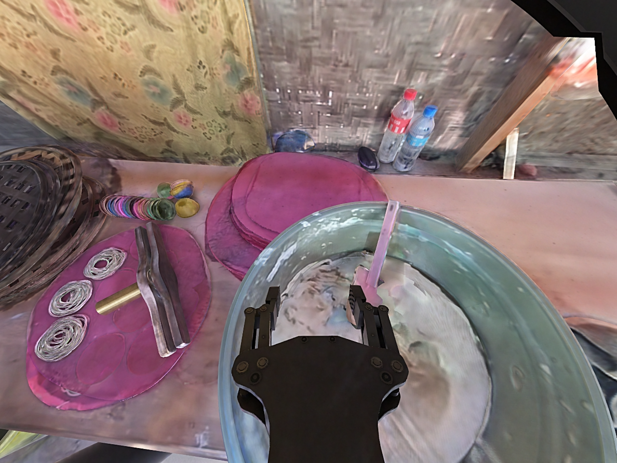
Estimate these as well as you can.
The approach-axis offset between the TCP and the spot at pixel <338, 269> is 23 cm.
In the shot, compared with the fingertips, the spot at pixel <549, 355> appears lower.
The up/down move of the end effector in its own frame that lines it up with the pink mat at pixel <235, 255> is 13 cm down.
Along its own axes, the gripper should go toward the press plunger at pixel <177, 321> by 25 cm to the left and 19 cm down.
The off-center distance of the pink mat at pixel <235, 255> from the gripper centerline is 18 cm to the left.
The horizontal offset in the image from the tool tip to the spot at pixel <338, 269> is 6 cm to the right.
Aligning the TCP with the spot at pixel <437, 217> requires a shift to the right.
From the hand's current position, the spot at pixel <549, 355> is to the right.
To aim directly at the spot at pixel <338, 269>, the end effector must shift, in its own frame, down.
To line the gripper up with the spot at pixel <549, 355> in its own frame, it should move 30 cm to the right and 12 cm down.
